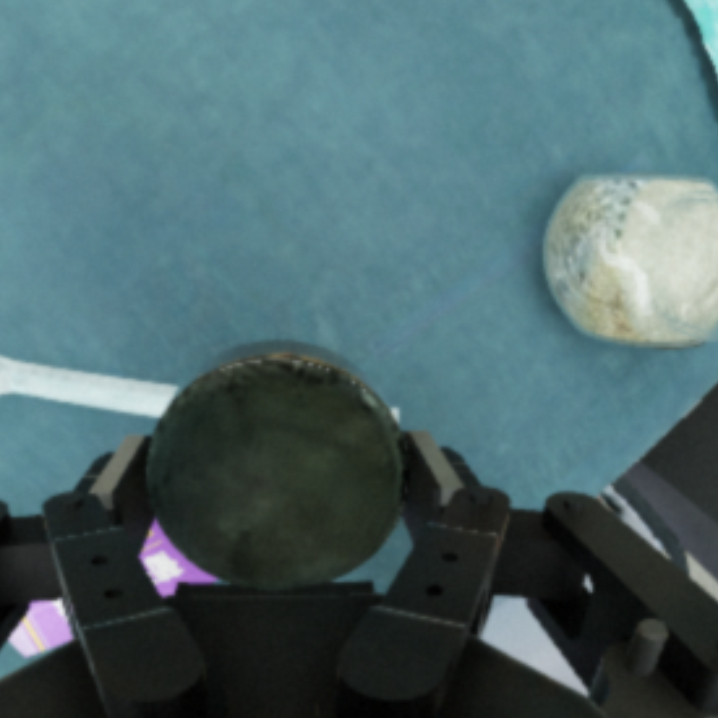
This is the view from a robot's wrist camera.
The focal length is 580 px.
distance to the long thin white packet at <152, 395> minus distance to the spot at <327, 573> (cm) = 13.8
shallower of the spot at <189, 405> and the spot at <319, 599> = spot at <319, 599>
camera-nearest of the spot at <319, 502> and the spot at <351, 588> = spot at <351, 588>
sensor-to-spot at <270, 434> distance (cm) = 13.4
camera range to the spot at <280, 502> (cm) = 13.9
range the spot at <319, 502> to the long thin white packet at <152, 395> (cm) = 17.2
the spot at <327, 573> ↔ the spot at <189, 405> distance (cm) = 5.7
